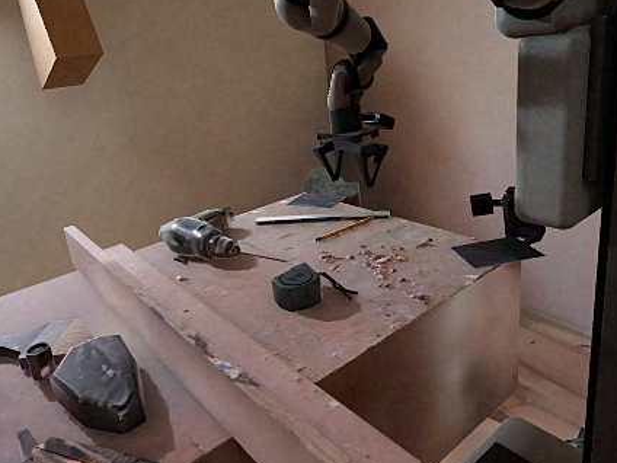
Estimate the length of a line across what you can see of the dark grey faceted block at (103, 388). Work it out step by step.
Physical size ≈ 10.5 cm
Edge pixels: (61, 405), (139, 374)
Size in the image = √((139 - 61)² + (405 - 374)²) = 84 px
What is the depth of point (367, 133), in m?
0.843
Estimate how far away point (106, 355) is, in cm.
61.6
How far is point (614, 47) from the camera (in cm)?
63.3
